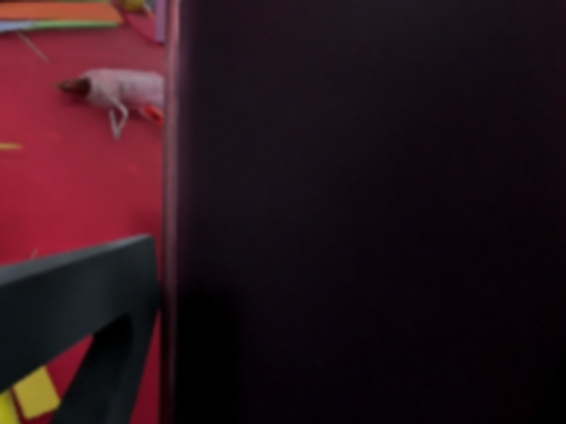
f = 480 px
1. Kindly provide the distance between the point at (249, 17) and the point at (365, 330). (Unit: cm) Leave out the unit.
6
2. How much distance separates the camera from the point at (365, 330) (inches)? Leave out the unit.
3
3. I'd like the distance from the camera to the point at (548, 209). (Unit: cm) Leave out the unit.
9
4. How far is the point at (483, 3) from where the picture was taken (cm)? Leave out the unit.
8
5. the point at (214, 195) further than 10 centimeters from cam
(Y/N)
N
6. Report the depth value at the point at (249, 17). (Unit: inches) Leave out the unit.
3
